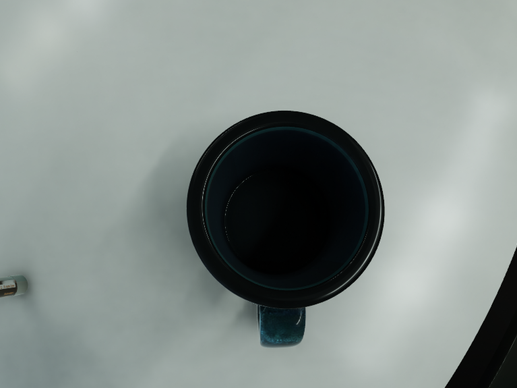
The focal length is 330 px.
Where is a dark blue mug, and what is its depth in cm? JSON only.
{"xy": [313, 232], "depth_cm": 24.1}
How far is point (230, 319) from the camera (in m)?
0.241
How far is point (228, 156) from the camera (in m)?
0.176
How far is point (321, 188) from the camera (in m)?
0.241
